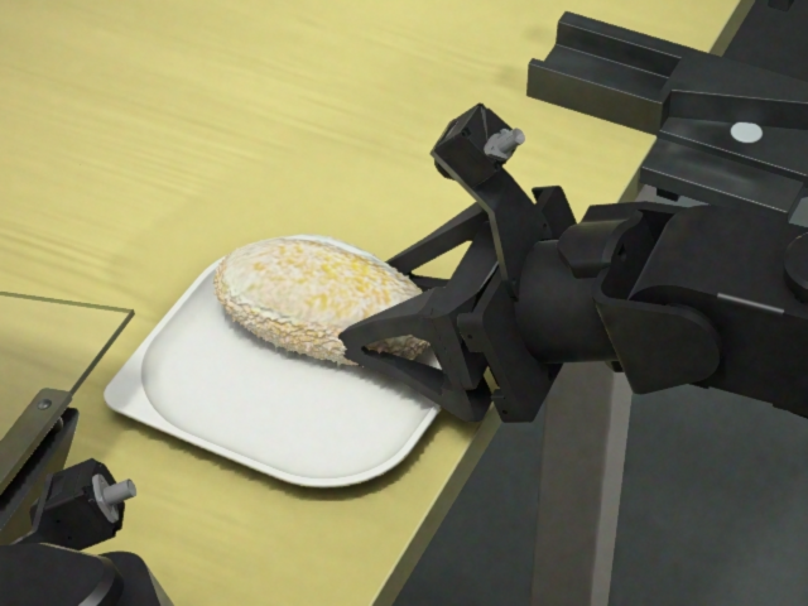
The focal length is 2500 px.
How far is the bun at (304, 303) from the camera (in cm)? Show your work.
Physical span ≈ 6.0 cm
Edge pixels: (280, 347), (341, 239)
Span in pixels = √((341 - 280)² + (347 - 239)²) = 124 px
Depth = focal length · physical span / span in pixels = 2500 · 6.0 / 124 = 121.0 cm
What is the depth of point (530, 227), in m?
1.14
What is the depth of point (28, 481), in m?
1.08
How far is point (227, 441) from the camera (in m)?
1.17
